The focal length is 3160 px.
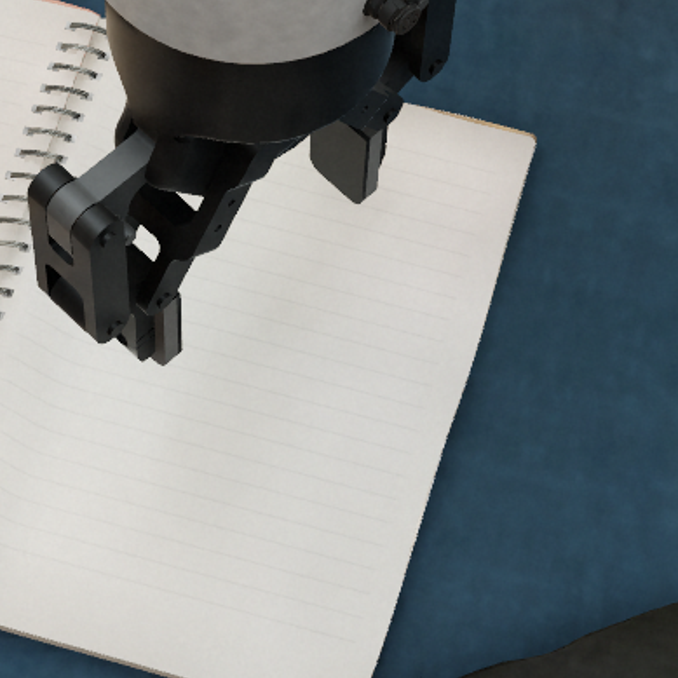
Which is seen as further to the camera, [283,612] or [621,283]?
[621,283]

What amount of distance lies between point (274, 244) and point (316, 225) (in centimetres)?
1.5

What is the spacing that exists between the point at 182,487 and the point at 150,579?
3.1 centimetres

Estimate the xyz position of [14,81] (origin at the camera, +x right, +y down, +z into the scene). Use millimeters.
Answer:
(-103, -82, 1007)

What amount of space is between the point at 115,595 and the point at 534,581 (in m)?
0.124

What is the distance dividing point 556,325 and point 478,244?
36 mm

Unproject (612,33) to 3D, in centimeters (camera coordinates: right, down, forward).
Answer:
(9.0, -10.1, 104.0)

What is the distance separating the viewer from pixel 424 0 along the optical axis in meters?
0.861

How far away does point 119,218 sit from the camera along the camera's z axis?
0.811 metres

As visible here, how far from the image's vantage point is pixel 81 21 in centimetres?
101.9

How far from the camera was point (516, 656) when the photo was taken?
933 millimetres

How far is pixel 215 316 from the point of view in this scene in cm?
97.7

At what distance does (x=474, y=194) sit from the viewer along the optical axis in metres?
1.003

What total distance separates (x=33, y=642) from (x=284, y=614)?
0.074 meters

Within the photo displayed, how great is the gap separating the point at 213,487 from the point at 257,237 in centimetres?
8.8

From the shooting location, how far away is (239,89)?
2.551 ft

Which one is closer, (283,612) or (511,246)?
(283,612)

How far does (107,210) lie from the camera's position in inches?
31.92

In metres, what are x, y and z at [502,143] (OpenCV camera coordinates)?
(0.053, -0.063, 1.012)

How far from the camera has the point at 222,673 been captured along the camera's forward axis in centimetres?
92.1
